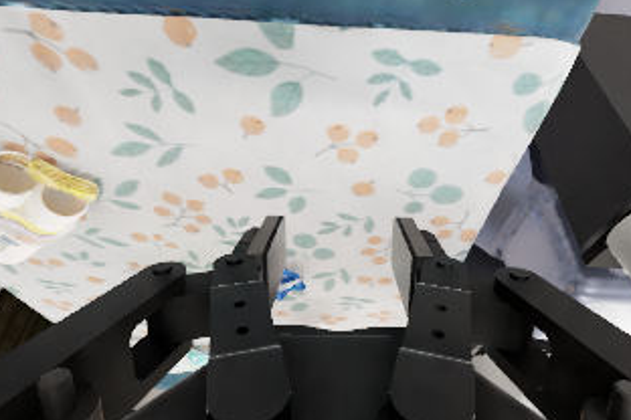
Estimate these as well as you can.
Along the line the hand is pointing, how far ahead of the fingertips does the surface at x=217, y=172 lie in inches? Tell me briefly.
9.8in ahead.
up or down, end-effector frame, gripper line to the surface at x=144, y=37, how far
(in inches) Tell me briefly.
Approximately 3.5in up.
If we only count the gripper's forward direction, how far is the surface at x=144, y=37 from the fingertips in inches? Tell me briefly.
Still 6.5in.
What direction, left or right, puts the gripper in line with the surface at x=217, y=172? Tell me briefly.
The answer is left.
